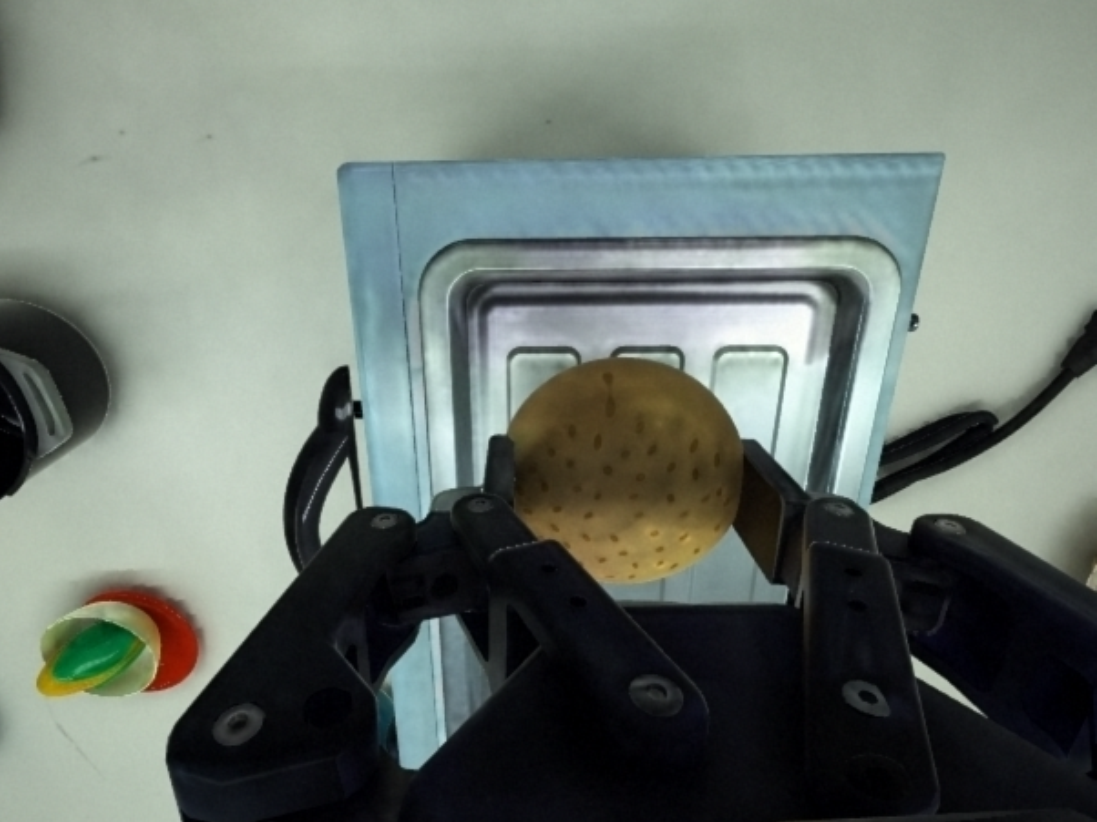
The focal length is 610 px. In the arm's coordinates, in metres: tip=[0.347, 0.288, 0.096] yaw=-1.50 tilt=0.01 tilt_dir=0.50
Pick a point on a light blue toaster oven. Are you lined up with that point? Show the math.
Light blue toaster oven: pixel (886, 192)
Spot straight below the gripper: (596, 407)
Error right in the image ≈ 0.080 m
Error up in the image ≈ 0.072 m
Image right, in the arm's axes = (cos(yaw), sin(yaw)) = (cos(-1.50), sin(-1.50)) = (0.071, -0.997)
Image up, in the arm's axes = (-sin(yaw), cos(yaw)) = (0.997, 0.071)
Move = error right × image right + error up × image up = 0.080 × (0.071, -0.997) + 0.072 × (0.997, 0.071) = (0.077, -0.075) m
Goal = tip + move = (0.347, 0.288) + (0.077, -0.075) = (0.424, 0.213) m
Distance to move = √(0.077² + (-0.075)²) = 0.107 m
Lined up (within 0.02 m)? 0.107 ≥ 0.02, so no
